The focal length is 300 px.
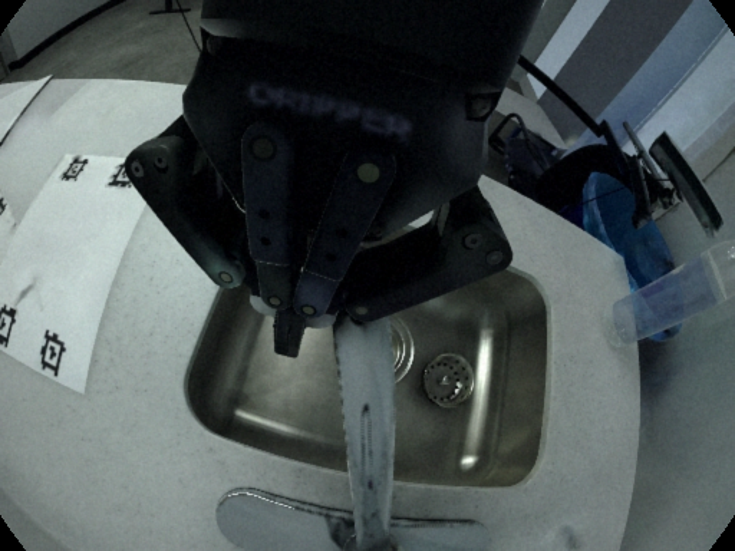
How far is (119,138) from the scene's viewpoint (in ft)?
0.964

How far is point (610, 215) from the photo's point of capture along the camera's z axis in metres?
0.792

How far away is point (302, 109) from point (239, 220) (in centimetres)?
5.9

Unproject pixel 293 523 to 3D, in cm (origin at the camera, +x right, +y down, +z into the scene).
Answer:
(-5.8, 19.3, 17.5)

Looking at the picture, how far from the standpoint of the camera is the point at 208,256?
0.090m

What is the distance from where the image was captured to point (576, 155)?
0.721 metres

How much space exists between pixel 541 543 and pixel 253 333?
1.516 feet

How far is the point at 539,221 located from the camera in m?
0.415

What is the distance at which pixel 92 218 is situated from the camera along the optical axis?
24.1 cm

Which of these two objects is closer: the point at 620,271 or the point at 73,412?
the point at 73,412

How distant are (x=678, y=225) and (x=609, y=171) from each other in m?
0.442

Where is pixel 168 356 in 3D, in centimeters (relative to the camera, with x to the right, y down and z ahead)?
(-17.4, 7.1, 21.8)

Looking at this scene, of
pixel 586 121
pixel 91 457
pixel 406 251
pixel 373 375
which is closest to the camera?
pixel 406 251

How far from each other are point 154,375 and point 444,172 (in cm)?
27.0

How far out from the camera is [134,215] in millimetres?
258

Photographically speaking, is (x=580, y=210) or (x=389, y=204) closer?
(x=389, y=204)

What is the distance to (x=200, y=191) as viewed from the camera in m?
0.095
